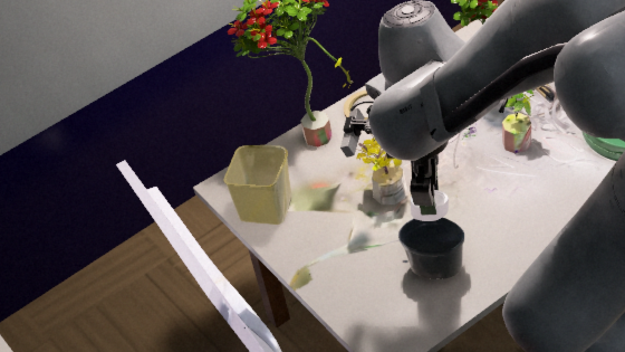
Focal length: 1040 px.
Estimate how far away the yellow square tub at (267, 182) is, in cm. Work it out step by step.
Actual span ~ 13.3 cm
Edge pixels: (257, 145), (257, 223)
Span in pixels = 223 - 145 = 78 px
Distance = focal length * actual span / span in pixels = 1040 * 13.3 / 78 = 177.3 cm
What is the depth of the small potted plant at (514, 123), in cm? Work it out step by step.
Actual span ~ 5.0 cm
Edge pixels: (502, 123), (530, 123)
Span in pixels = 530 - 502 = 28 px
Distance = focal length * actual span / span in pixels = 1040 * 5.0 / 28 = 185.7 cm
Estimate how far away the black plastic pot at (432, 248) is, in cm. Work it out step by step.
Actual span ~ 9.3 cm
Edge pixels: (404, 248), (463, 248)
Span in pixels = 463 - 404 = 59 px
Distance = focal length * actual span / span in pixels = 1040 * 9.3 / 59 = 163.9 cm
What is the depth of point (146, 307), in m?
2.20
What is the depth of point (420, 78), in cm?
127.2
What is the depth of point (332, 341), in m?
2.08
